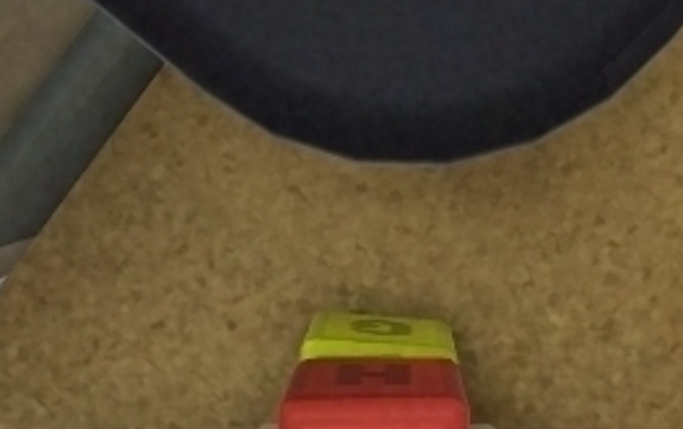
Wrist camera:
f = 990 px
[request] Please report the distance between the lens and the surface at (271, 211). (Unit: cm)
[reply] 24.3 cm.
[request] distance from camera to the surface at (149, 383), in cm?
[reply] 24.9 cm.
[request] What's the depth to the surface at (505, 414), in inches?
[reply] 9.6 in.
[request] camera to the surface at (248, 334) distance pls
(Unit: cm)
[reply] 24.6 cm.
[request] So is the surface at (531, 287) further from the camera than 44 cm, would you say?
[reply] No.
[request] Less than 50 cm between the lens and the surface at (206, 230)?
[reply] Yes.
